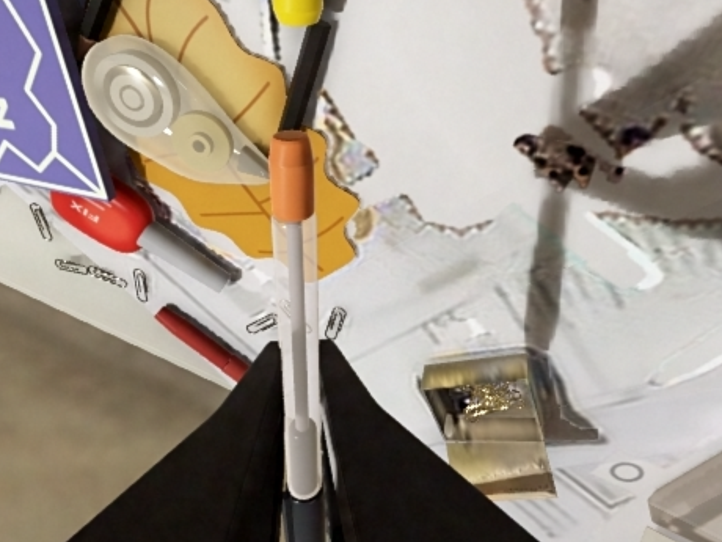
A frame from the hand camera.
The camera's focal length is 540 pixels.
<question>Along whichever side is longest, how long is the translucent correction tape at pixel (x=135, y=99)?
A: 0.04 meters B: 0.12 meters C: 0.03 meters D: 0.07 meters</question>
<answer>D: 0.07 meters</answer>
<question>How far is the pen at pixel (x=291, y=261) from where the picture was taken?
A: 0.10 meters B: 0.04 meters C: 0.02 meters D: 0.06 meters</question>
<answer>A: 0.10 meters</answer>
